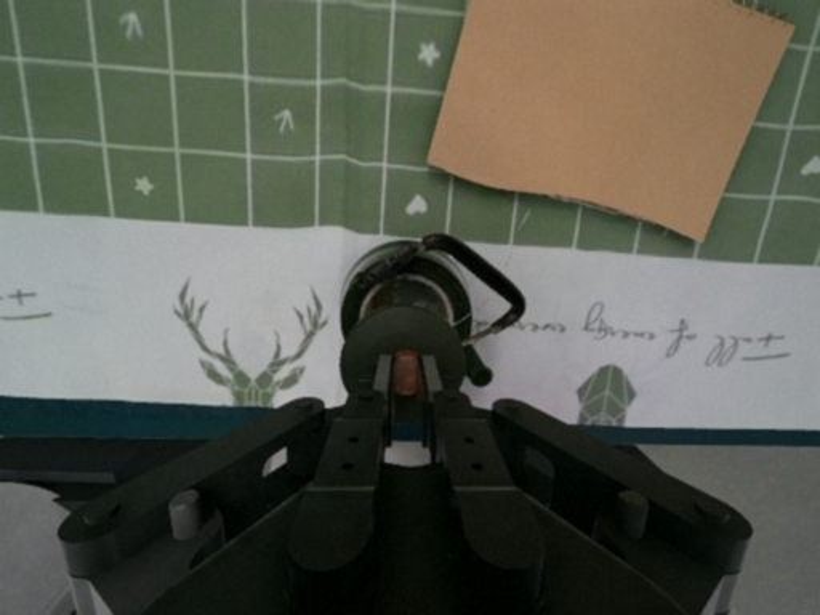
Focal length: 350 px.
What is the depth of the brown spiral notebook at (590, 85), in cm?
23.6
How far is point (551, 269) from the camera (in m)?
0.262
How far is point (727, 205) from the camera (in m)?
0.254
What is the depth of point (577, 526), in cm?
8.4
